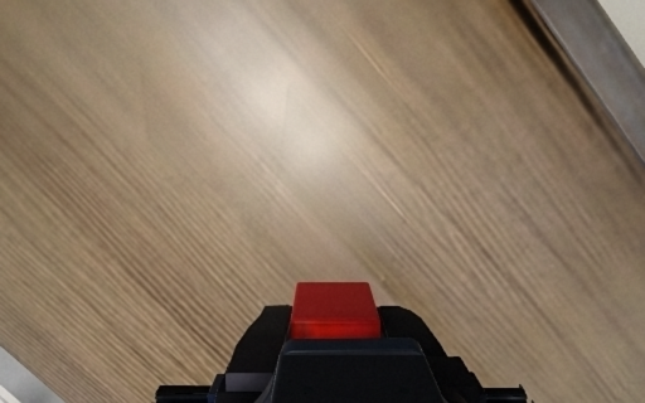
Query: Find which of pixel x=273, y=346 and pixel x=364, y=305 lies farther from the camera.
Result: Pixel x=364, y=305.
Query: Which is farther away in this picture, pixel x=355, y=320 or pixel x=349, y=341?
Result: Pixel x=355, y=320.
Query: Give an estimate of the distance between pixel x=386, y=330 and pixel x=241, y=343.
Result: 0.045 m.
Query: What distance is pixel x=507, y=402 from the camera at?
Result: 0.104 m.
